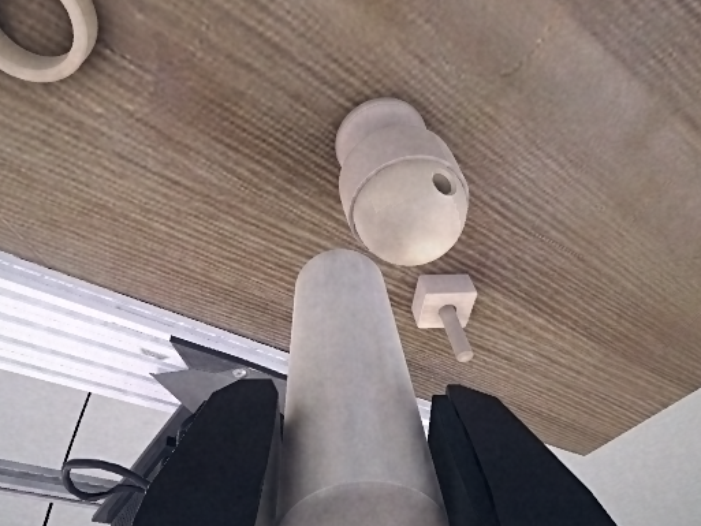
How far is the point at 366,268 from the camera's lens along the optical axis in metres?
0.150

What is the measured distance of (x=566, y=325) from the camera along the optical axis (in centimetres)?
34.3

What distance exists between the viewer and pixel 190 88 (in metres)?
0.206

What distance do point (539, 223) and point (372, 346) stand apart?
201mm

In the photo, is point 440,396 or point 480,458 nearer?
point 480,458

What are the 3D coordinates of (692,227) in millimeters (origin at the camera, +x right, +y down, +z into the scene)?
(198, -20, 300)

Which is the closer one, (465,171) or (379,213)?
(379,213)

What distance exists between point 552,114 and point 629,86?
0.035 m

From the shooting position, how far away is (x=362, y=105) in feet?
0.719

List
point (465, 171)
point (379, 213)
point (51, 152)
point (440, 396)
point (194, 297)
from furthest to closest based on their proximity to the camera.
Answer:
point (194, 297)
point (465, 171)
point (51, 152)
point (379, 213)
point (440, 396)

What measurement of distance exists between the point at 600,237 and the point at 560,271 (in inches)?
1.15

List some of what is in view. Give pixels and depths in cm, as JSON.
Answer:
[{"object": "wooden cube", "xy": [427, 313], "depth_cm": 28.9}, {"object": "wooden ball", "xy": [414, 213], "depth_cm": 17.1}, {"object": "tall thick wooden cylinder", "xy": [360, 406], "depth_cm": 9.1}, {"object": "wooden egg cup", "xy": [387, 133], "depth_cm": 18.9}, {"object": "thin wooden cylinder", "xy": [461, 353], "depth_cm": 26.2}]

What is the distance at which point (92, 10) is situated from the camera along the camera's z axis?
7.04 inches

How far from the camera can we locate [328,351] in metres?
0.108

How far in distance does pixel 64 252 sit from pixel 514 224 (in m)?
0.238

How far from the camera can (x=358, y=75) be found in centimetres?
21.4

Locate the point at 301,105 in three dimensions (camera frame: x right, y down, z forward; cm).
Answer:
(-2.2, -6.9, 21.8)

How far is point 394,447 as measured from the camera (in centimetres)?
8.4
